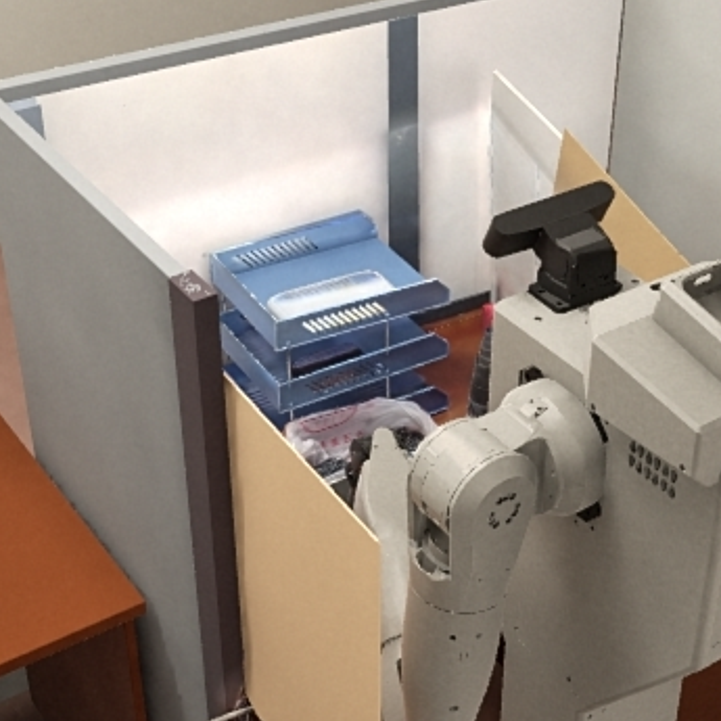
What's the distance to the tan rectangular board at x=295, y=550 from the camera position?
1.86 m

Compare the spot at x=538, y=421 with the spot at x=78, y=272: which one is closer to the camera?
The spot at x=538, y=421

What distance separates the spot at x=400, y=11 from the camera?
2.59 m

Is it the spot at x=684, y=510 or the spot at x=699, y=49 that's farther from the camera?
The spot at x=699, y=49

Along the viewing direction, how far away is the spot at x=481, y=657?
1.73 m

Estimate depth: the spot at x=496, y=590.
1.69 m

